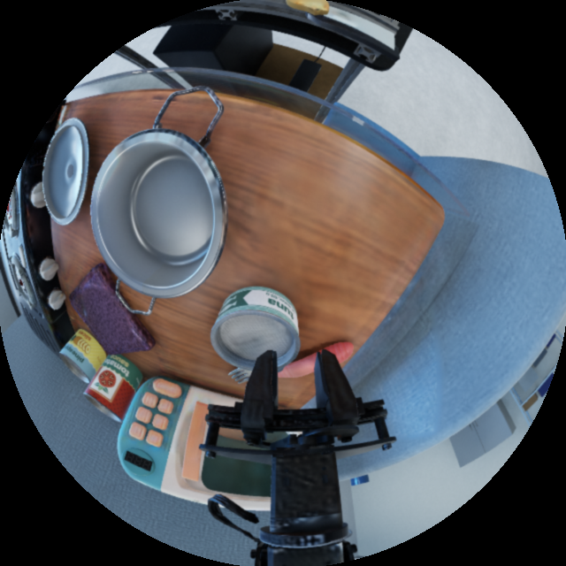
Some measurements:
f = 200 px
Going by depth from the camera, is the purple cloth near column 126, row 325 the nearer one relative to the tuna can near column 258, row 310? Format: JSON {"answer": false}
In terms of depth, which comes first from the camera: the point at column 76, row 238 or the silver pot lid near column 72, row 216? Format: JSON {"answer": "silver pot lid near column 72, row 216"}
Distance to the point at column 225, row 398 exceeds distance to the point at column 356, row 162 by how much, in mm? Format: JSON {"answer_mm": 114}
Range to the point at column 103, row 393, in mm? Format: JSON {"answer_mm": 143}
Identify the one closer to the camera: the point at column 337, row 181 or the point at column 236, row 362. Format: JSON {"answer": "point at column 337, row 181"}
